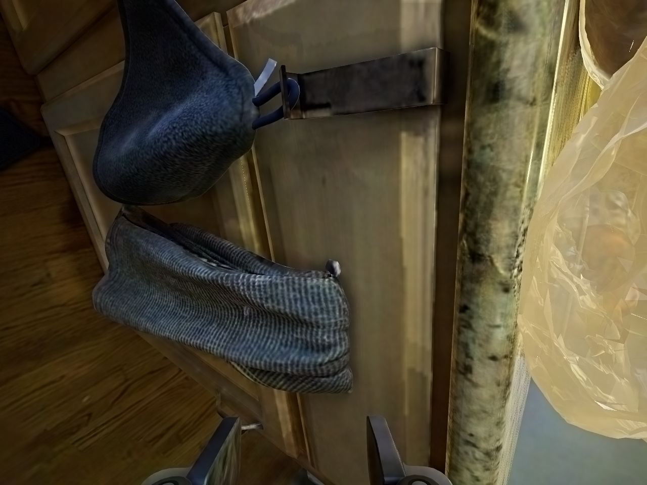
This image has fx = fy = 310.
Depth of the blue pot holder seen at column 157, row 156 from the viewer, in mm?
Approximately 230 millimeters.
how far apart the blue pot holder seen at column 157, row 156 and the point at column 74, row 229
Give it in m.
Best guess: 0.70 meters.
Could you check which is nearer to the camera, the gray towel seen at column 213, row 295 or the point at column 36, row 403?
The gray towel seen at column 213, row 295 is in front.
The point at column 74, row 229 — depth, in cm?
About 74 centimeters.
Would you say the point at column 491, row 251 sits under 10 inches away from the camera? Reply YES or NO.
YES.
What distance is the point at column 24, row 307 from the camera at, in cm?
I'd estimate 69 centimeters.
